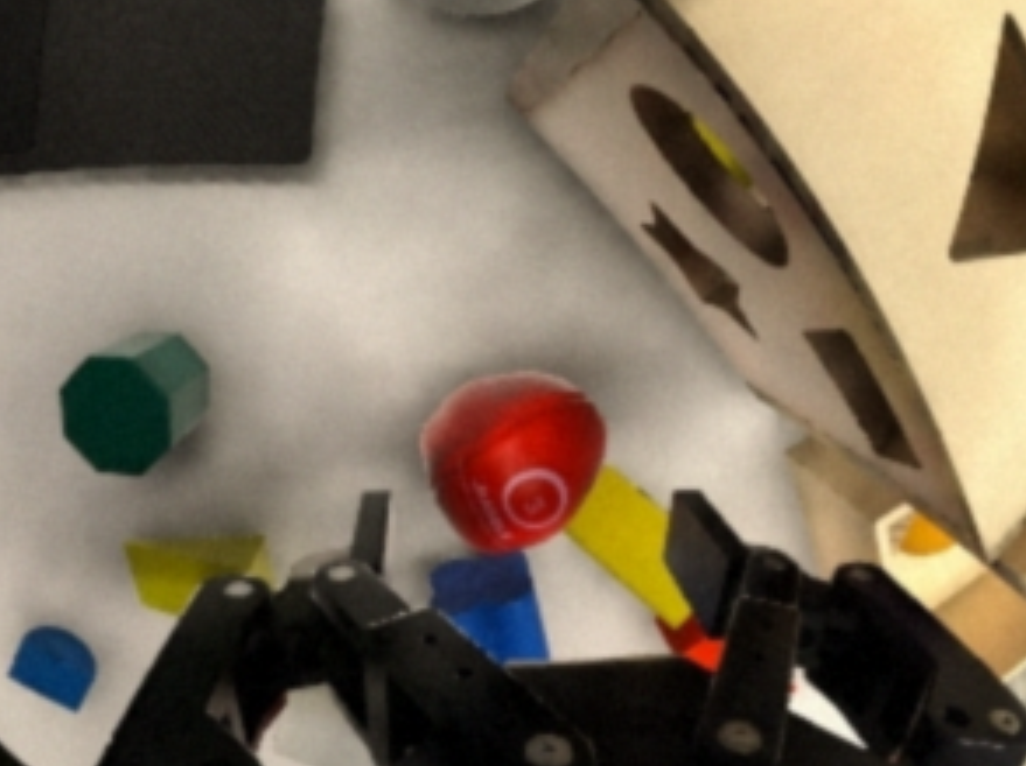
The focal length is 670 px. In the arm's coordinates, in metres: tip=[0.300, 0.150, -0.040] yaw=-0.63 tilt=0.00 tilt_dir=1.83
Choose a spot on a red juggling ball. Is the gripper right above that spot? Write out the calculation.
Red juggling ball: at (527, 491)
Spot straight below the gripper: (527, 502)
Offset right in the picture: about 0.000 m
Offset up in the picture: about 0.003 m
Picture right, in the arm's axes = (cos(yaw), sin(yaw)) = (cos(-0.63), sin(-0.63)) = (0.808, -0.589)
Picture up, in the arm's axes = (-sin(yaw), cos(yaw)) = (0.589, 0.808)
Move = offset right * picture right + offset up * picture up = 0.000 * (0.808, -0.589) + 0.003 * (0.589, 0.808) = (0.002, 0.002) m
Target = tip + move = (0.300, 0.150) + (0.002, 0.002) = (0.302, 0.152) m
Distance to move = sqrt(0.002^2 + 0.002^2) = 0.003 m
Lined up (within 0.02 m)? 0.003 < 0.02, so yes
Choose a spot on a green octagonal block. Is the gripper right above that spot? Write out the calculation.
Green octagonal block: at (138, 386)
Spot straight below the gripper: (527, 502)
Offset right in the picture: about -0.111 m
Offset up in the picture: about 0.029 m
Picture right, in the arm's axes = (cos(yaw), sin(yaw)) = (cos(-0.63), sin(-0.63)) = (0.808, -0.589)
Picture up, in the arm's axes = (-sin(yaw), cos(yaw)) = (0.589, 0.808)
Move = offset right * picture right + offset up * picture up = -0.111 * (0.808, -0.589) + 0.029 * (0.589, 0.808) = (-0.073, 0.089) m
Target = tip + move = (0.300, 0.150) + (-0.073, 0.089) = (0.227, 0.239) m
Distance to move = sqrt((-0.073)^2 + 0.089^2) = 0.115 m
Lined up (within 0.02 m)? 0.115 >= 0.02, so no
